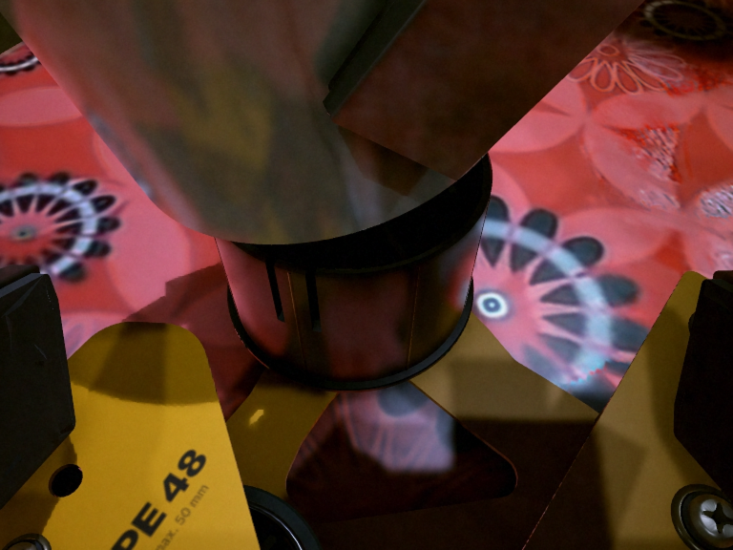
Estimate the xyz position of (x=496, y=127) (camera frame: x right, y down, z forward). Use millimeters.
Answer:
(18, -21, 78)

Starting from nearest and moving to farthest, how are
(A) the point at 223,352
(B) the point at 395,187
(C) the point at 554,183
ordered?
(B) the point at 395,187
(A) the point at 223,352
(C) the point at 554,183

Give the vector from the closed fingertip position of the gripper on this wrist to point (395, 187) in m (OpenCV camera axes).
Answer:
(0.004, -0.026, 0.013)

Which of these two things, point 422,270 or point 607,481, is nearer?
point 607,481

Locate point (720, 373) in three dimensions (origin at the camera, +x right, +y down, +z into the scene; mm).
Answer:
(44, 12, 69)

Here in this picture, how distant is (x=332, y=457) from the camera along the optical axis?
0.504 feet

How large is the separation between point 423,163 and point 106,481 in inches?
2.63

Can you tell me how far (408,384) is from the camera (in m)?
0.168

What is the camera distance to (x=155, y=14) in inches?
2.46

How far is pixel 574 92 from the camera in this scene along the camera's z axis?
265mm

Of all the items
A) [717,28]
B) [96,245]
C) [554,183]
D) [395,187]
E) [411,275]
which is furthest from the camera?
[717,28]

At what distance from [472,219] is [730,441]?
74 mm

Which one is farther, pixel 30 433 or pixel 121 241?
pixel 121 241

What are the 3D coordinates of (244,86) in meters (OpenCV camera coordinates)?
(-0.015, -0.024, 0.070)

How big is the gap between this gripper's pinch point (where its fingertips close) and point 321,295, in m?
0.050

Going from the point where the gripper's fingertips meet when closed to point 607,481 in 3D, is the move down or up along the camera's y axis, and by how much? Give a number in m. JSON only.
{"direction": "down", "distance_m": 0.020}

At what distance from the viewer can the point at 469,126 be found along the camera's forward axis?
7.6 centimetres

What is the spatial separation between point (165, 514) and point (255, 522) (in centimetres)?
1.5

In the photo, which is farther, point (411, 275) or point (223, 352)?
point (223, 352)

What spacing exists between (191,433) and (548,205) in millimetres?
170

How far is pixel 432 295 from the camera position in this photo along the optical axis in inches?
5.40

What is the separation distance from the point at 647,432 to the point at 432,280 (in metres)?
0.057

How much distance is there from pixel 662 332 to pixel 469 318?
0.259 ft

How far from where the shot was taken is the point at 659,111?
0.258 m

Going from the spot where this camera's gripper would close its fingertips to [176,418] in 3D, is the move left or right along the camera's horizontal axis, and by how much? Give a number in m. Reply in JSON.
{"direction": "left", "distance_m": 0.032}

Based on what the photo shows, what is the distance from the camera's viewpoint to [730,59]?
288 millimetres

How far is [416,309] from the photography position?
0.138 meters
